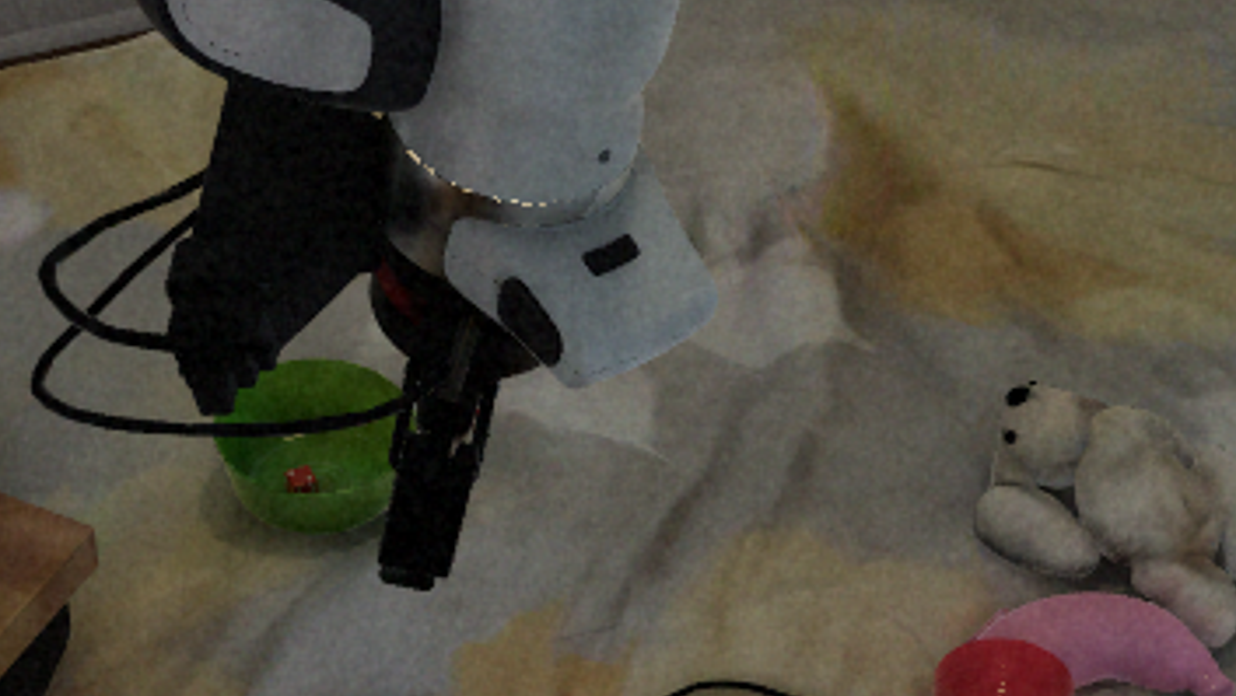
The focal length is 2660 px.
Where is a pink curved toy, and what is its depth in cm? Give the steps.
Pixel: (1132, 645)
Edge pixels: (984, 625), (1210, 656)
Span in pixels = sqrt((1210 - 984)^2 + (656 - 625)^2) = 228 px
True span ≈ 13.2 cm
Depth = focal length * true span / span in pixels = 2660 * 13.2 / 228 = 154.0 cm
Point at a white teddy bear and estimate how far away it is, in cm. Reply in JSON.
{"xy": [1111, 449], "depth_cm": 155.1}
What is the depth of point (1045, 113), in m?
1.89
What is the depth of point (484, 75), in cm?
83.0
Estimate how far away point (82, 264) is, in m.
1.71
